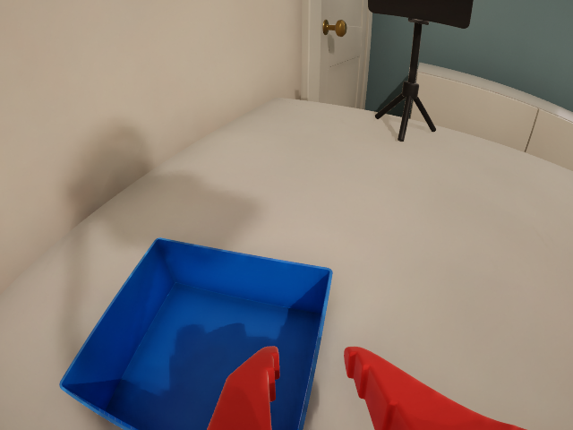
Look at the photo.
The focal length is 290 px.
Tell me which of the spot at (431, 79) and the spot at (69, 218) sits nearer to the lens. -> the spot at (69, 218)
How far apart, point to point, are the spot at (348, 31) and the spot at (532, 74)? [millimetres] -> 1003 millimetres
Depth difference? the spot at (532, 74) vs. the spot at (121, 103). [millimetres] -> 687 millimetres
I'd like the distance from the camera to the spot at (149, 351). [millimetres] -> 147 millimetres
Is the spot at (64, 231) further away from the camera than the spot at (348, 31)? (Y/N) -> N
